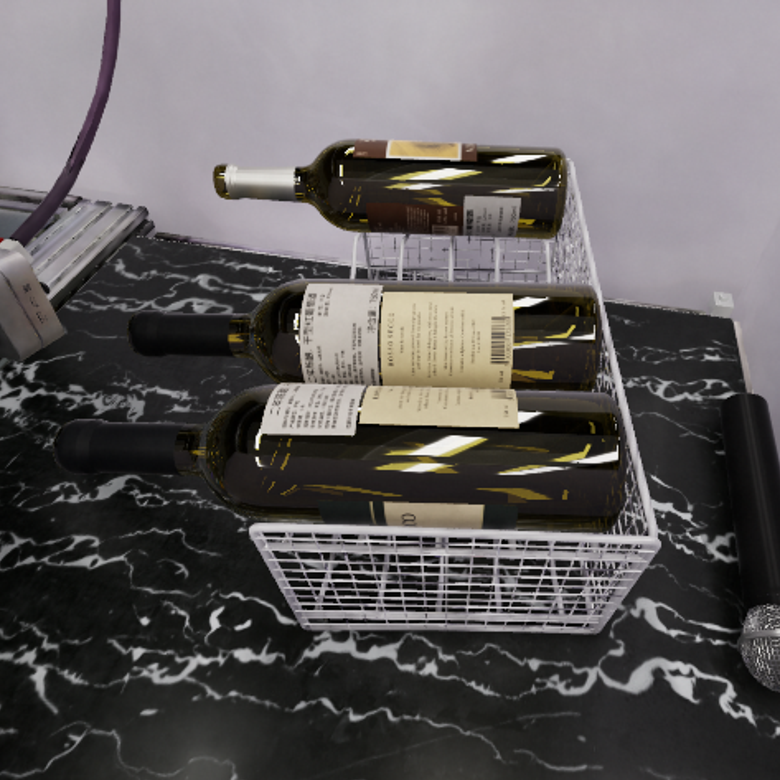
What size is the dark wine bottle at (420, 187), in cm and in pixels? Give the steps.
Actual span: about 29.3 cm
Opposite edges: (212, 179), (567, 194)
Span in pixels = sqrt((567 - 212)^2 + (194 - 179)^2) = 355 px
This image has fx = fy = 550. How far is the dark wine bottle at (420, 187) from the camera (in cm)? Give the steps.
Depth = focal length * actual span / span in pixels = 550 * 29.3 / 355 = 45.4 cm
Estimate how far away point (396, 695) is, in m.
0.353
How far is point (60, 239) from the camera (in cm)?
66.0
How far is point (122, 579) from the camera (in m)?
0.396
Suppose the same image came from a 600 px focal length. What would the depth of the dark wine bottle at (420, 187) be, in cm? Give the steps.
Depth = focal length * actual span / span in pixels = 600 * 29.3 / 355 = 49.5 cm
